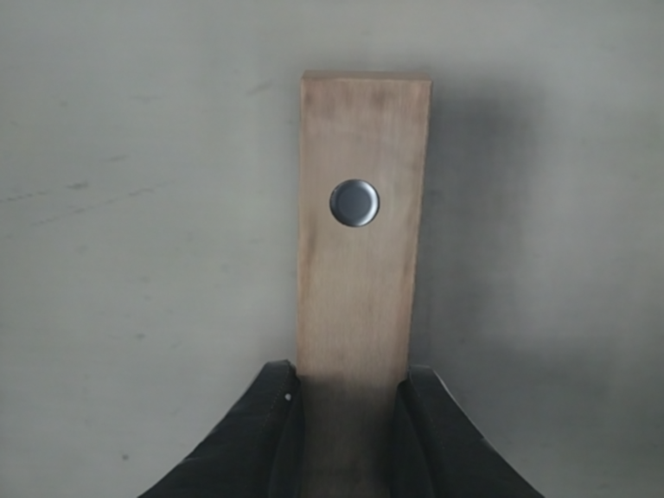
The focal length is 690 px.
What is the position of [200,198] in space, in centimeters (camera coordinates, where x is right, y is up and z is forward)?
(-2.5, 1.0, 13.1)

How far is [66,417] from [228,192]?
6.6cm

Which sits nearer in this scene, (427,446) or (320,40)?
(427,446)

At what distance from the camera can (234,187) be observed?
0.13 m

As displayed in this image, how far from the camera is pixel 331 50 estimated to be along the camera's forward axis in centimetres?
11.9

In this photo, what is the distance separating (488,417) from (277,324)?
0.05m

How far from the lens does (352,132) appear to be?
0.307 ft

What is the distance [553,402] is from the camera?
0.482ft

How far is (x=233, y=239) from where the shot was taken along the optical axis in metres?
0.13

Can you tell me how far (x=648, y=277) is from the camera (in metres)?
0.14

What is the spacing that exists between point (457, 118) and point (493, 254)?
0.03 m

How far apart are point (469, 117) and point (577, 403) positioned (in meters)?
0.07

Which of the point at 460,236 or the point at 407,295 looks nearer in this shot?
the point at 407,295

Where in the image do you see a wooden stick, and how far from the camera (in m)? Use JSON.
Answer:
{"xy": [345, 224], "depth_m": 0.099}

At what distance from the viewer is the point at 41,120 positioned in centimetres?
12.6

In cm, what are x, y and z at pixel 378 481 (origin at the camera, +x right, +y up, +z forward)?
(0.8, -3.9, 11.7)

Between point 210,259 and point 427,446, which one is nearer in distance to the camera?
point 427,446

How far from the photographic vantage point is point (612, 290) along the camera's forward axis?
0.14 m
